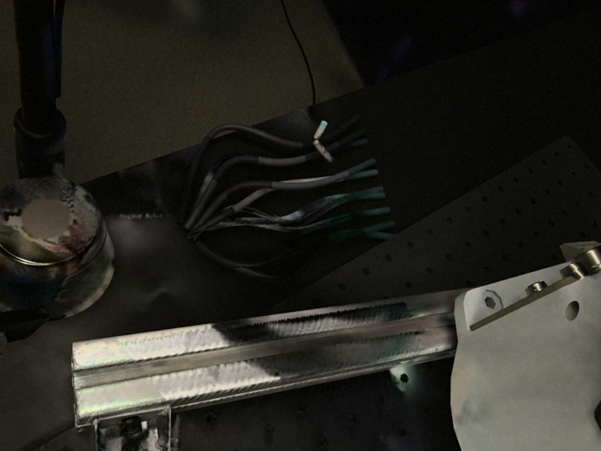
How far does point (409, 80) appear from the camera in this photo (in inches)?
21.86

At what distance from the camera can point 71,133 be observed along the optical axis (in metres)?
1.332

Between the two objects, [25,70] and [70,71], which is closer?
[25,70]

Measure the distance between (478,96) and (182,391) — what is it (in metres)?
0.441

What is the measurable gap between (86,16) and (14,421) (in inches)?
56.87

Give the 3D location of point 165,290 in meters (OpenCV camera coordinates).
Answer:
(-0.088, 0.043, 0.367)

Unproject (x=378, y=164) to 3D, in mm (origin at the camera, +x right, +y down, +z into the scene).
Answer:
(68, -53, 488)

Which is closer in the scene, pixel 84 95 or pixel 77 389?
pixel 77 389

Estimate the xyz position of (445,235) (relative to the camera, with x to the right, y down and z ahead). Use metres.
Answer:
(0.120, 0.008, 0.461)

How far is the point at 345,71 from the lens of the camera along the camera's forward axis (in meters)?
1.795

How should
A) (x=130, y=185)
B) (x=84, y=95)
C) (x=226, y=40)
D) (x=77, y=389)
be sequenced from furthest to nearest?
(x=226, y=40) > (x=84, y=95) > (x=130, y=185) > (x=77, y=389)

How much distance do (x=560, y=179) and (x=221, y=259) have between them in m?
0.359

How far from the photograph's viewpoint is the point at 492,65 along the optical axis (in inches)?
24.33

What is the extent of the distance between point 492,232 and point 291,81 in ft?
4.248

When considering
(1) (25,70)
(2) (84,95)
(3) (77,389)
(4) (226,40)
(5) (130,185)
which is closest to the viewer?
(3) (77,389)

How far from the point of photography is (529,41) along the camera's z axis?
66.8 centimetres

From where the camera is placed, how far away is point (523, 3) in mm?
1270

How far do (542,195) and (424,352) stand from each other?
253 millimetres

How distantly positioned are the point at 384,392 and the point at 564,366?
5.27 inches

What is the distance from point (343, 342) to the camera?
1.154 feet

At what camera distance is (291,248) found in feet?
1.276

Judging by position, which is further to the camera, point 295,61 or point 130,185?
point 295,61

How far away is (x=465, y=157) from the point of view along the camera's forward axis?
0.532 metres
